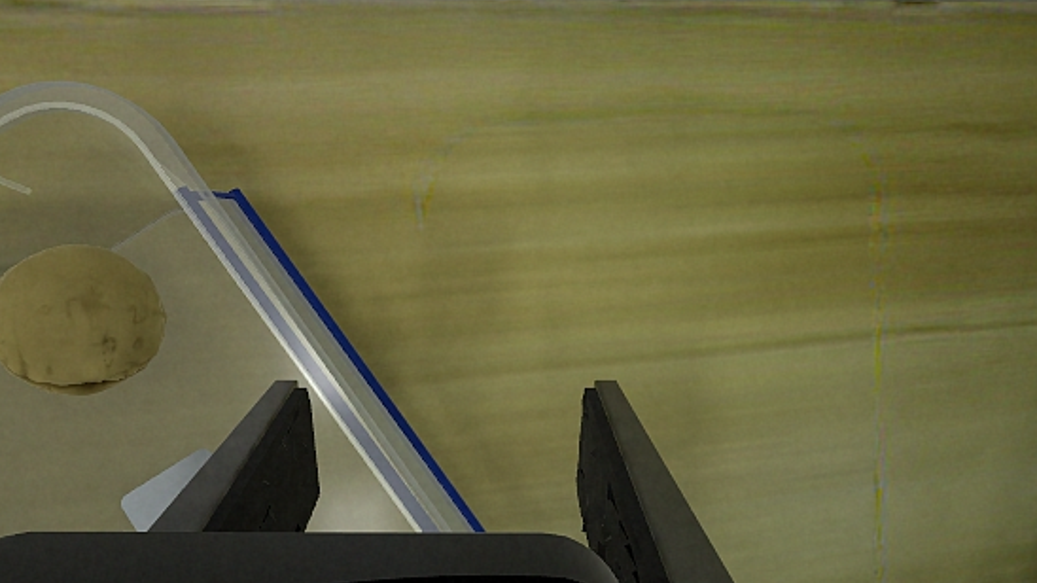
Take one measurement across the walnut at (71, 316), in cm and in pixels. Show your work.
Actual span ≈ 3.8 cm
Edges: (39, 252), (107, 387)
Span in the image = √((107 − 39)² + (387 − 252)²) = 151 px
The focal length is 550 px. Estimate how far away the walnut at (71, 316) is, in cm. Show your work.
Distance from the camera = focal length × actual span / span in the image = 550 × 3.8 / 151 = 13.8 cm
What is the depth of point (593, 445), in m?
0.090
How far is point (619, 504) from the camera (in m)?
0.073
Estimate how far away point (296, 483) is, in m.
0.093
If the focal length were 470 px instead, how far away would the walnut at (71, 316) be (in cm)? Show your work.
Distance from the camera = focal length × actual span / span in the image = 470 × 3.8 / 151 = 11.8 cm
